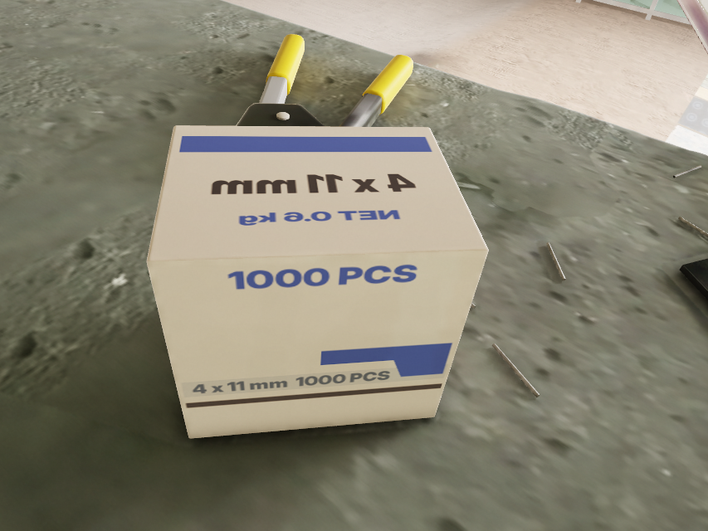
[request] Along the viewing direction, how far away is the white carton box near (362,245)?
A) 389 mm
B) 187 mm
C) 90 mm
D) 43 mm
[reply] B) 187 mm
[request] the depth at point (85,525)?
A) 101 mm
B) 148 mm
C) 216 mm
[reply] C) 216 mm
[request] Measure the straight-line distance from the white carton box near (362,245) to point (400,85).
A) 368 mm
B) 1020 mm
C) 221 mm
D) 612 mm
[reply] A) 368 mm
[request] What is the depth value of point (479,385)?
A) 280 mm
B) 69 mm
C) 139 mm
D) 567 mm
[reply] A) 280 mm
[request] In terms of distance to the camera, which is greater: point (400,85) or point (212,22)?
A) point (212,22)
B) point (400,85)
[reply] A) point (212,22)
[request] How far do you reckon point (212,22) is from point (2,276)?
A) 893 mm
B) 423 mm
[reply] B) 423 mm
